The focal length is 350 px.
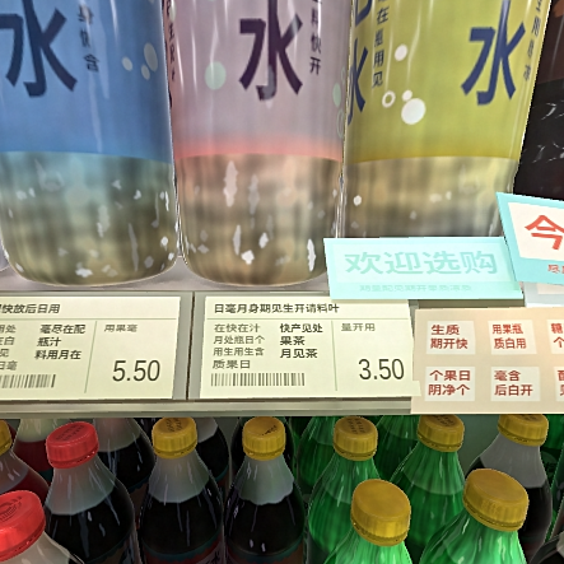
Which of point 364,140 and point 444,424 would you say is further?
point 444,424

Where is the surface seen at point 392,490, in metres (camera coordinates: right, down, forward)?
(0.058, 0.110, 0.175)

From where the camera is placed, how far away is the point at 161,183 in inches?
5.13

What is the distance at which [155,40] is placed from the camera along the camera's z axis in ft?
0.412

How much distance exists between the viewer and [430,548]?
199 mm

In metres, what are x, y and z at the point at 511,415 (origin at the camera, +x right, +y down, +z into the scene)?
(0.163, 0.097, 0.245)

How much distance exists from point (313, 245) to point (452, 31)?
2.75 inches

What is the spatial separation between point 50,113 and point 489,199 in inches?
5.31

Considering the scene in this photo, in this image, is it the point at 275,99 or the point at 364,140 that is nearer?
the point at 275,99

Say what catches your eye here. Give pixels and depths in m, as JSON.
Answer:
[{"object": "sparkling water bottle", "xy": [248, 119], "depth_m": 0.107}]

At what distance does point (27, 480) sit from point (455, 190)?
0.310 metres

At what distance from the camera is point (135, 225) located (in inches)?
4.77

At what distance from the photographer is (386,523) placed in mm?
157

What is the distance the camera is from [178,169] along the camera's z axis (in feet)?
0.408

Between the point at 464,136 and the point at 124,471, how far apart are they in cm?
30.9

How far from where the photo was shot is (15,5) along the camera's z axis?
100mm

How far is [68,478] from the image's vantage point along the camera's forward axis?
21.0cm
